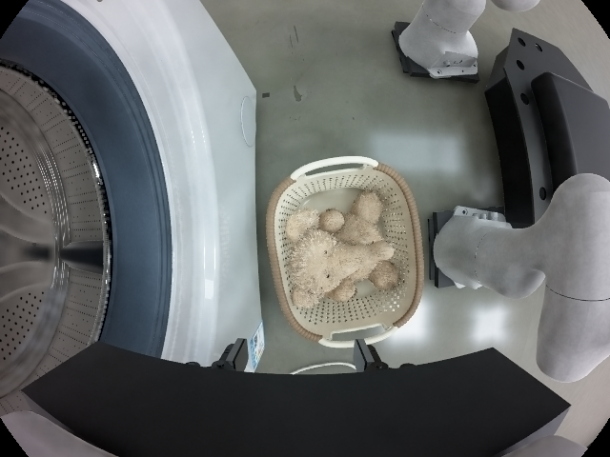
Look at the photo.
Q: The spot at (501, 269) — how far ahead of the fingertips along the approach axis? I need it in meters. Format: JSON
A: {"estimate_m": 0.088}
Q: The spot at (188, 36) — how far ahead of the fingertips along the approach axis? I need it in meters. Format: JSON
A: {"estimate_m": 0.024}
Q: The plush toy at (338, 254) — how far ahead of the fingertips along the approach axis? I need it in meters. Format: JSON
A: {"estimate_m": 0.196}
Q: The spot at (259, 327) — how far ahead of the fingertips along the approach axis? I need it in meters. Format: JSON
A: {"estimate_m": 0.295}
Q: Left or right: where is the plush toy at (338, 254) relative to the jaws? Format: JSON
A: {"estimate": "right"}
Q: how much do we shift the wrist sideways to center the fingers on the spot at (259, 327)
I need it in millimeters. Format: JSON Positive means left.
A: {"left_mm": 92}
